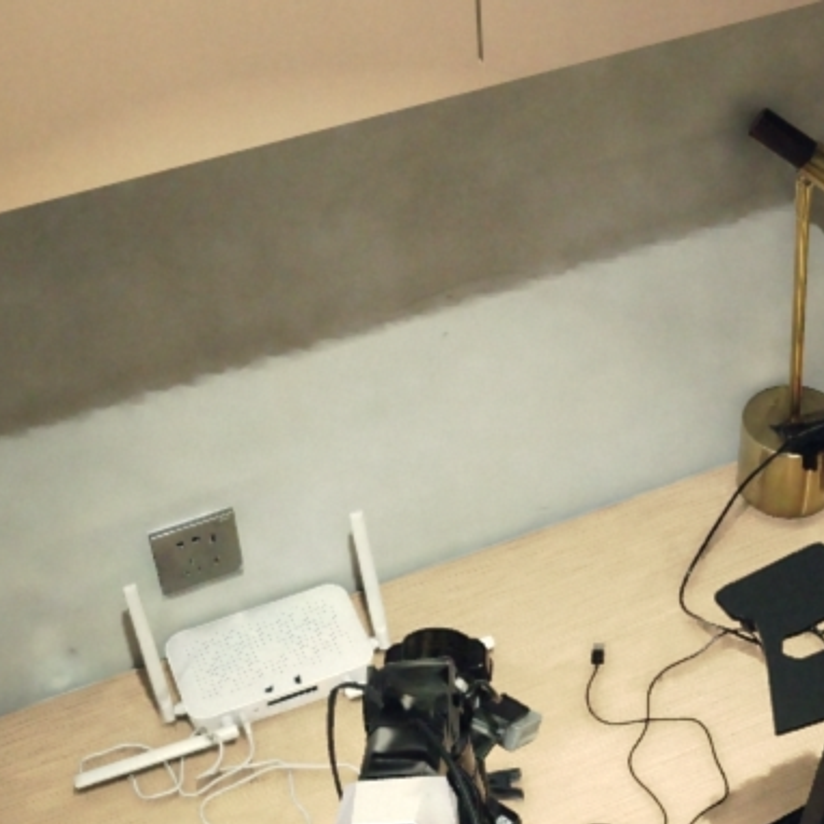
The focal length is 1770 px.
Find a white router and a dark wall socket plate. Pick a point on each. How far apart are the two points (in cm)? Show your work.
White router: at (264, 667), depth ≈ 181.5 cm
Dark wall socket plate: at (206, 542), depth ≈ 177.3 cm
Offset across the image ≈ 13.9 cm
Depth offset = 181.5 - 177.3 = 4.2 cm
Straight-line distance = sqrt(offset across the image^2 + depth offset^2) = sqrt(13.9^2 + 4.2^2) = 14.5 cm
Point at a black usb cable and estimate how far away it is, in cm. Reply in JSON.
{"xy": [596, 652], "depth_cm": 186.7}
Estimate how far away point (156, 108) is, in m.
1.119
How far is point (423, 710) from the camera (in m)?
1.195
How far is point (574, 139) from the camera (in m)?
1.662
